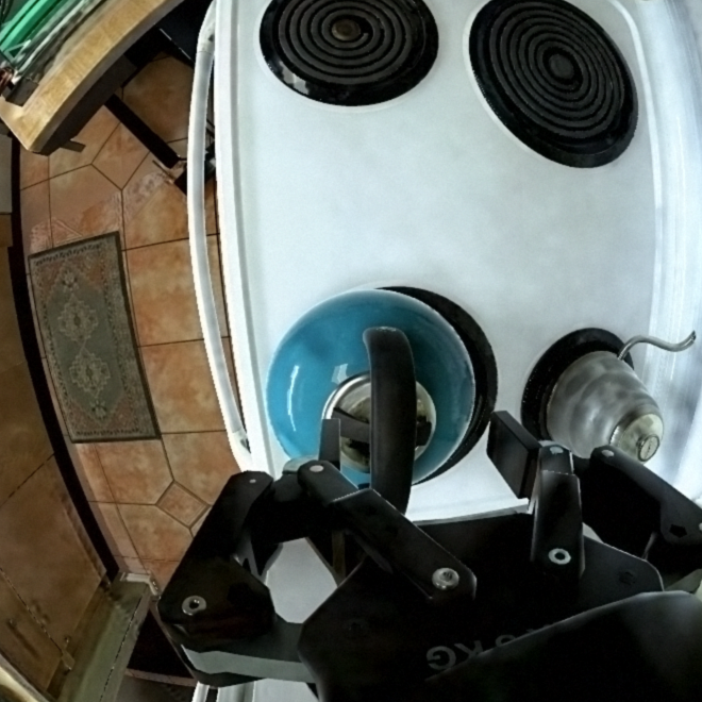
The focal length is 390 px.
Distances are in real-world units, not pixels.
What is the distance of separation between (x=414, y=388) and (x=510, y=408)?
10.46 inches

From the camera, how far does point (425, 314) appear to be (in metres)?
0.328

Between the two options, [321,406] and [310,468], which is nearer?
[310,468]

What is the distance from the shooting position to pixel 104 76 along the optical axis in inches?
14.65

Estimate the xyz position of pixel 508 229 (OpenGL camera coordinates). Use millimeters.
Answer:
(172, 135, -393)

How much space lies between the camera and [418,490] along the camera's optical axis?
0.474 meters

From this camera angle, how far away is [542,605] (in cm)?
6.0

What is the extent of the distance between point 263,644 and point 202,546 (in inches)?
1.08

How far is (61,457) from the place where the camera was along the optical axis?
4.337 feet

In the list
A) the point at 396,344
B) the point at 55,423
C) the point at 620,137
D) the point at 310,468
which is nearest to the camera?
the point at 310,468

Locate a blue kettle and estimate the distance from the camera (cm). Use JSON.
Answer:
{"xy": [349, 338], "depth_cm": 30.7}

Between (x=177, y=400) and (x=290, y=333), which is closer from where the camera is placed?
(x=290, y=333)

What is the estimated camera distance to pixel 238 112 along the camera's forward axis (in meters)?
0.345

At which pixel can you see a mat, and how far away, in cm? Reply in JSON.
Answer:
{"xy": [102, 394], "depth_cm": 131.7}

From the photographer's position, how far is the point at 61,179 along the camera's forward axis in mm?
1095

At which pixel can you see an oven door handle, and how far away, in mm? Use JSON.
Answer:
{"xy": [224, 386], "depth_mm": 487}

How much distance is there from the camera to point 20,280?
3.748 feet

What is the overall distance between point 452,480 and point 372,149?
0.401m

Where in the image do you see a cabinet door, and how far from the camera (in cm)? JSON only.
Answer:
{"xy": [16, 440], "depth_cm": 103.4}

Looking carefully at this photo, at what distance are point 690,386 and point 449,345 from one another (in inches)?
15.63

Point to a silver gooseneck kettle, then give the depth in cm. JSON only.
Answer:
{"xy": [584, 423], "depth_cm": 37.6}

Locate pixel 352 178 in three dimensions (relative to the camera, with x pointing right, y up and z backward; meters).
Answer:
(0.001, 0.175, -0.372)
